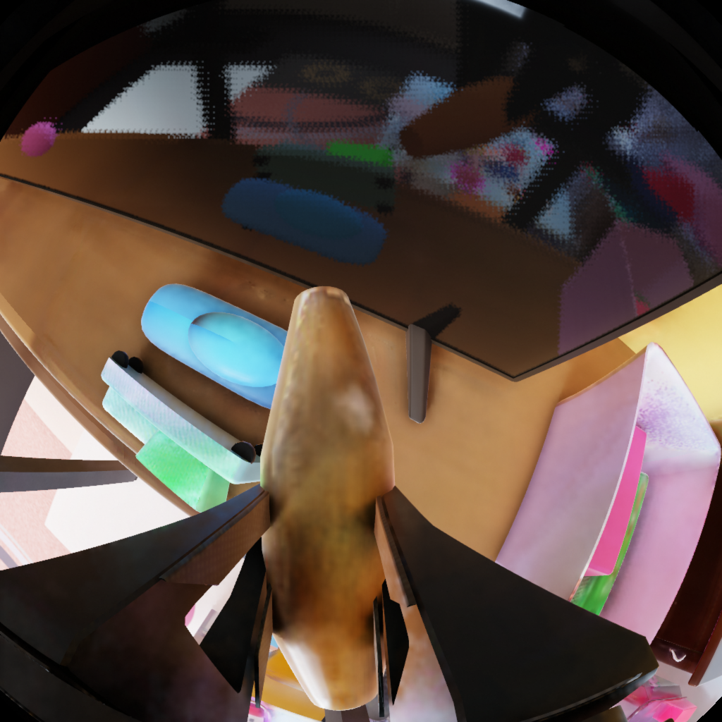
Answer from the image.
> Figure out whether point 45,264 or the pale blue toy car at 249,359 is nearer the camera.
the pale blue toy car at 249,359
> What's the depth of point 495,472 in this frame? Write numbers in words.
two hundred twenty-six millimetres
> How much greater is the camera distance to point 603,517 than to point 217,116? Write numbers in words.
twenty-seven millimetres
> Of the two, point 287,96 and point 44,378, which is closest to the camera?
point 287,96
